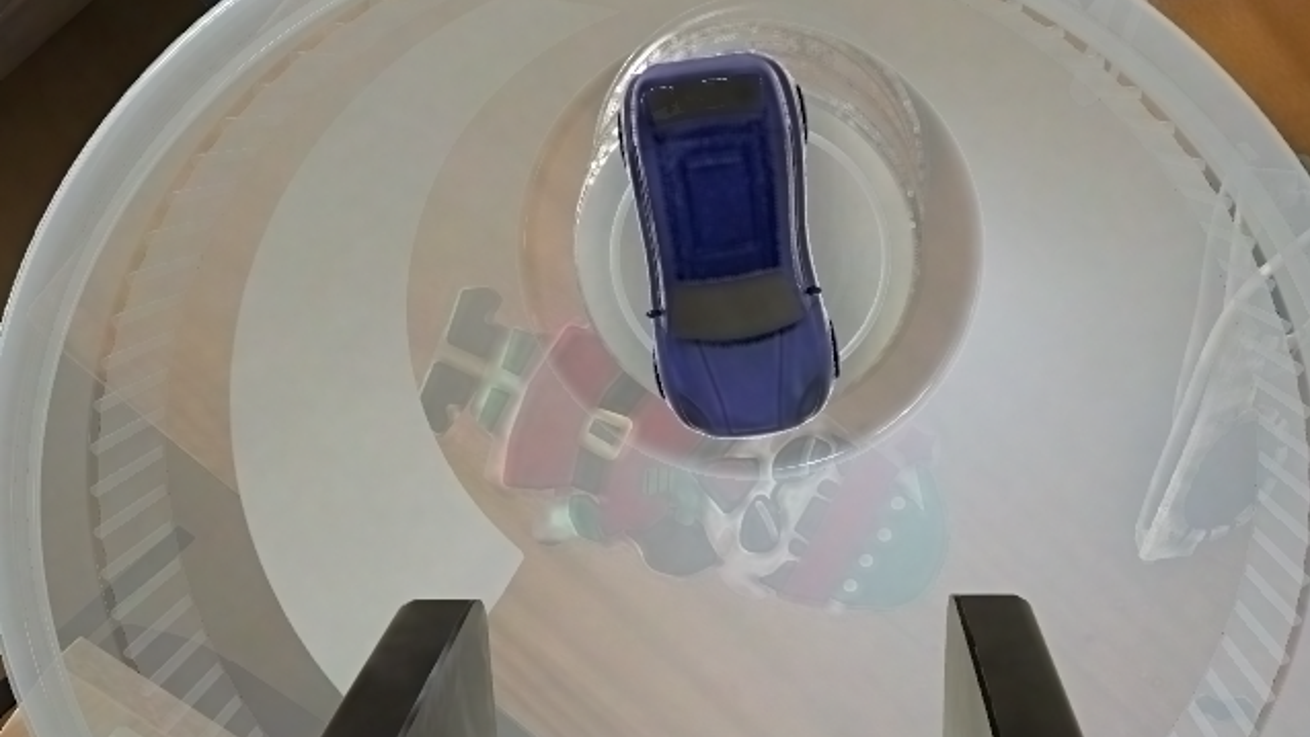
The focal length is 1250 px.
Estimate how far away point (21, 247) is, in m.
1.31
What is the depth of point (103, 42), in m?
1.25
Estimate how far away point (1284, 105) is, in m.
0.35
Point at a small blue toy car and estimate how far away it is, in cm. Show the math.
Location: (723, 380)
Edges: (702, 57), (757, 436)
Apparent size = √((757 − 702)² + (436 − 57)²) = 383 px
Physical size ≈ 6.7 cm
Depth = focal length × physical size ÷ apparent size = 1250 × 6.7 ÷ 383 = 21.9 cm
